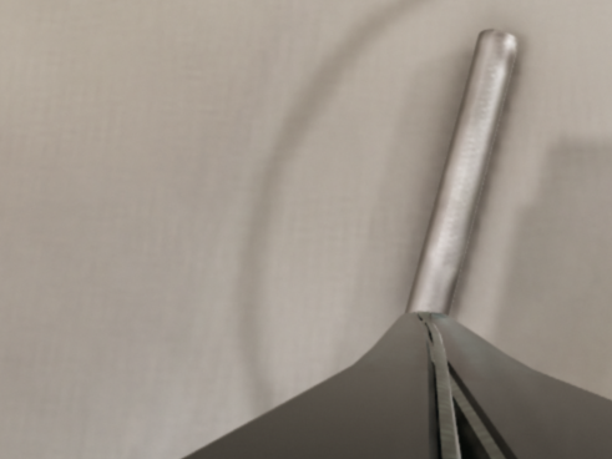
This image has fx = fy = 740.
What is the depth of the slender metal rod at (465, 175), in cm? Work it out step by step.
Actual size ≈ 1.1 cm
Endpoints: (442, 169), (483, 180)
Size in the image = √((483 - 442)² + (180 - 169)²) = 42 px
Depth = focal length · actual size / size in the image = 740 · 1.1 / 42 = 19.4 cm
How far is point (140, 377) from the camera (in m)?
0.185
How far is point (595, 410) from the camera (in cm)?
5.4
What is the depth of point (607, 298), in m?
0.188
